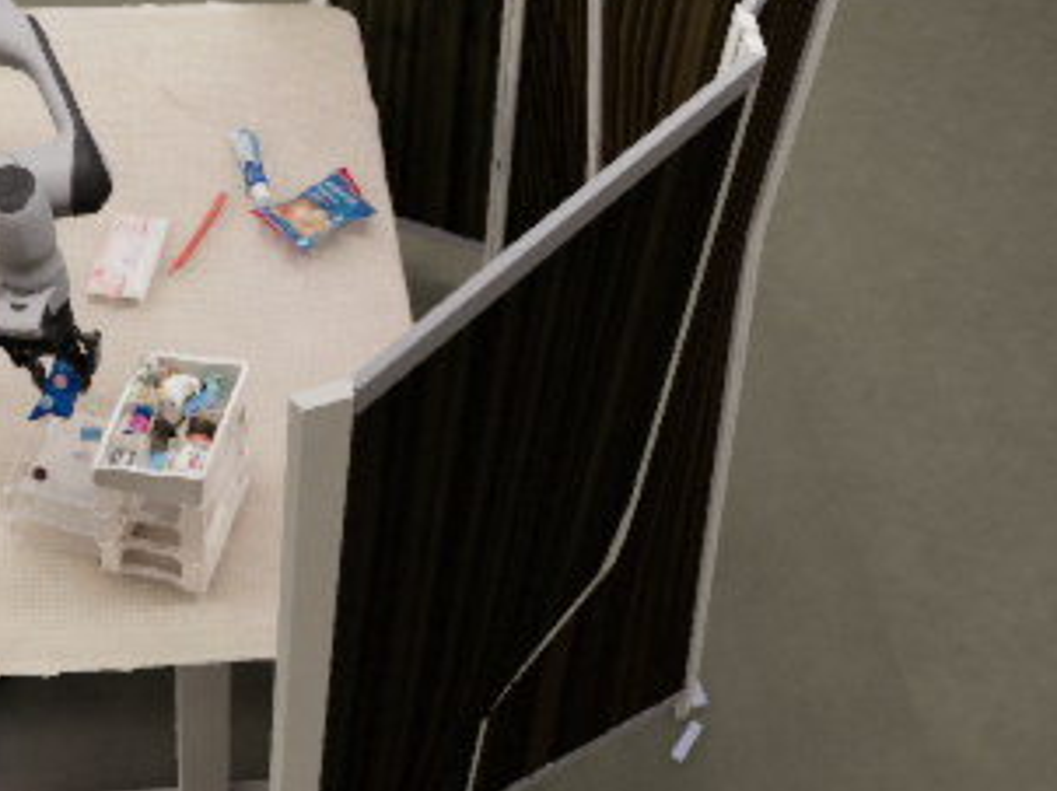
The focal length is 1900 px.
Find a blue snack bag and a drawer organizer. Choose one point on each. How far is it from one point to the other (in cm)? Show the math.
Blue snack bag: pixel (323, 211), depth: about 297.0 cm
Drawer organizer: pixel (82, 491), depth: about 258.2 cm
Difference across the image: about 57.5 cm
Depth difference = 297.0 - 258.2 = 38.8 cm
Straight-line distance = sqrt(difference across the image^2 + depth difference^2) = sqrt(57.5^2 + 38.8^2) = 69.4 cm
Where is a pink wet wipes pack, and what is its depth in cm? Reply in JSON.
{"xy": [131, 246], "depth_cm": 292.2}
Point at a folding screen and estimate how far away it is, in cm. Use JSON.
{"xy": [467, 477], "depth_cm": 173.5}
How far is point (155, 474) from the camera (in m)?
2.400
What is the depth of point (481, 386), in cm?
163.2
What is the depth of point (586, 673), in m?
3.011
